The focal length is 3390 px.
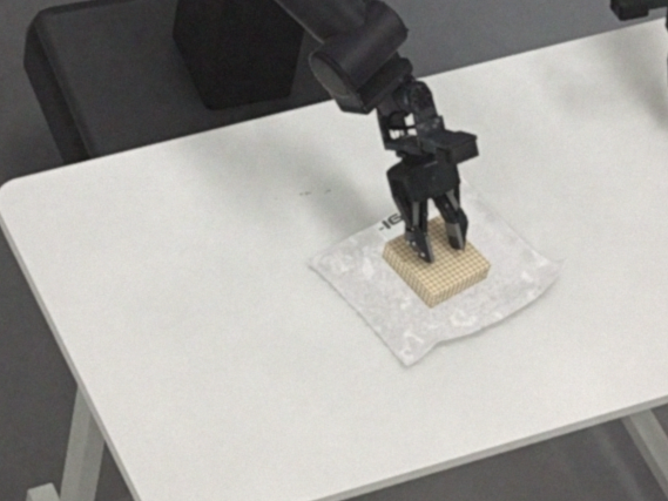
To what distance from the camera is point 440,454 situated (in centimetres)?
429.4

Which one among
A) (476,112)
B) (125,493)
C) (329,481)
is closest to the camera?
(329,481)

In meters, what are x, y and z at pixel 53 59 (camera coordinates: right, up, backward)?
(-0.445, 0.303, -5.368)

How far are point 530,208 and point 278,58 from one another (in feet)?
2.745

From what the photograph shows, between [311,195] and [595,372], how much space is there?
453 millimetres

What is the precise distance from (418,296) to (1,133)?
1.333 m

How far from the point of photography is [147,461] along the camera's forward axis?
4.217 metres

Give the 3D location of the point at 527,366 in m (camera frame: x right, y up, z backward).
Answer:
(0.252, -0.151, -4.404)

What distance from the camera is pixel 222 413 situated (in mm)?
4281

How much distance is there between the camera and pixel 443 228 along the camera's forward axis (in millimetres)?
4482

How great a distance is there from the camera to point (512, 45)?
588.1 centimetres

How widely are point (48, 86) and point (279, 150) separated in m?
0.889

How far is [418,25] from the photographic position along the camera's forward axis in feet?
19.280

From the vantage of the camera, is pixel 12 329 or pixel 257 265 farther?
pixel 12 329

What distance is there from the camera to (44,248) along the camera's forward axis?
440.3 centimetres

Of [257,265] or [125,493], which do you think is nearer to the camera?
[257,265]

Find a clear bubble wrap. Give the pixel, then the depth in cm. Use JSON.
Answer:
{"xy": [349, 275], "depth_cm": 444.7}

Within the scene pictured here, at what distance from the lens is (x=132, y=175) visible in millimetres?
4502
